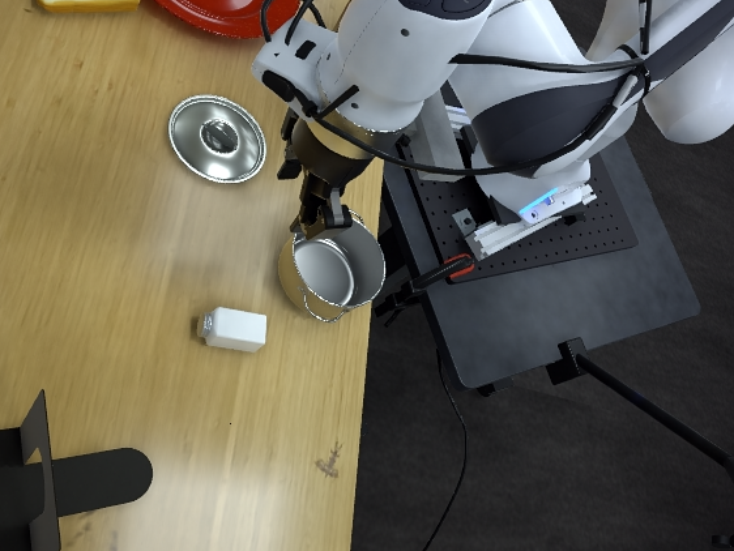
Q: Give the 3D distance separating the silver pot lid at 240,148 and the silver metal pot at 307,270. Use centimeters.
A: 17.0 centimeters
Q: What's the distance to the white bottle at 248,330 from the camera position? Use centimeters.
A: 77.3 centimeters
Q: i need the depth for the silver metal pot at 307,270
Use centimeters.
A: 87.7 centimeters
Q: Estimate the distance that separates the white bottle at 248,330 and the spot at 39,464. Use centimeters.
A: 23.1 centimeters
